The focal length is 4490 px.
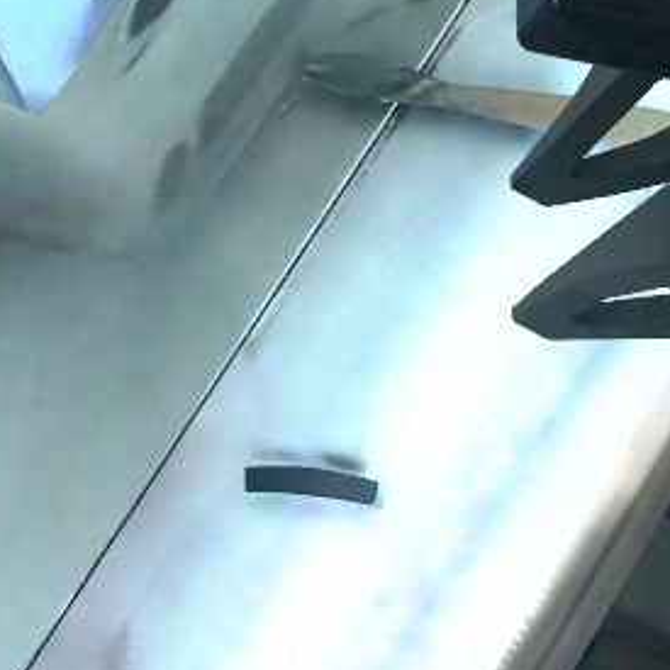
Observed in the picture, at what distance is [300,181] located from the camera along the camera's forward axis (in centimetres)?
116.0

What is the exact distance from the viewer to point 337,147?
1164 millimetres

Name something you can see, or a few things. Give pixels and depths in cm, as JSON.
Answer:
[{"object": "small dark fabric offcut", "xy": [335, 486], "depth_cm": 111.6}]

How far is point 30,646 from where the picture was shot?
3.625 ft

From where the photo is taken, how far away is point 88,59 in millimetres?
1058

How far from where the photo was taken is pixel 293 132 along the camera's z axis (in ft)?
3.828

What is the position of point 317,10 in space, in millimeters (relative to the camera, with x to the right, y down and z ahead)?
(-4, -85, 1176)

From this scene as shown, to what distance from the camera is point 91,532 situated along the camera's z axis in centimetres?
111.8

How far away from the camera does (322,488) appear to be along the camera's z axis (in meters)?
1.116

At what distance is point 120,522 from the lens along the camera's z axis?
1119 mm

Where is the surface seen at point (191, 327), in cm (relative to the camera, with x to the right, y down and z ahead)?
(-3.7, -0.2, 114.3)
